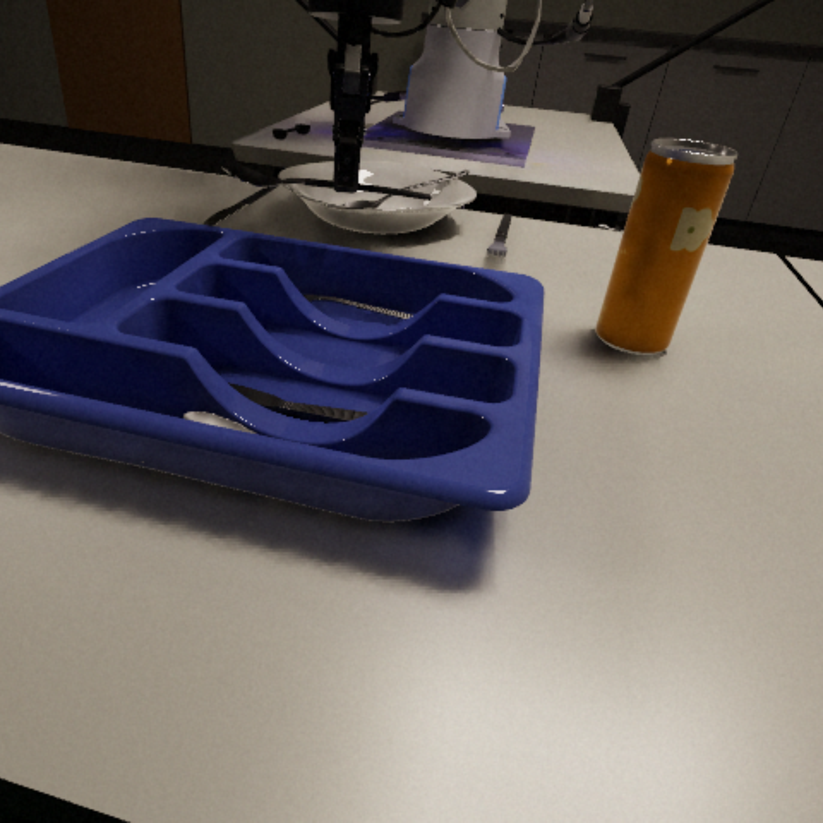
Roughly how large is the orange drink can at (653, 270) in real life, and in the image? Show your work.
Physical size: about 15.6 cm
Endpoints: (627, 351), (697, 140)
Size in the image = sqrt((697 - 627)^2 + (351 - 140)^2) = 222 px
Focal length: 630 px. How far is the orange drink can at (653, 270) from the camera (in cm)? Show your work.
Depth = focal length * physical size / size in the image = 630 * 15.6 / 222 = 44.3 cm
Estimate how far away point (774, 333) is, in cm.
54.5
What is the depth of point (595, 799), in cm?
21.2
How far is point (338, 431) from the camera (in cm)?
35.8
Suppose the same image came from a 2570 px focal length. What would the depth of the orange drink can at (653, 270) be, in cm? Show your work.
Depth = focal length * physical size / size in the image = 2570 * 15.6 / 222 = 180.6 cm
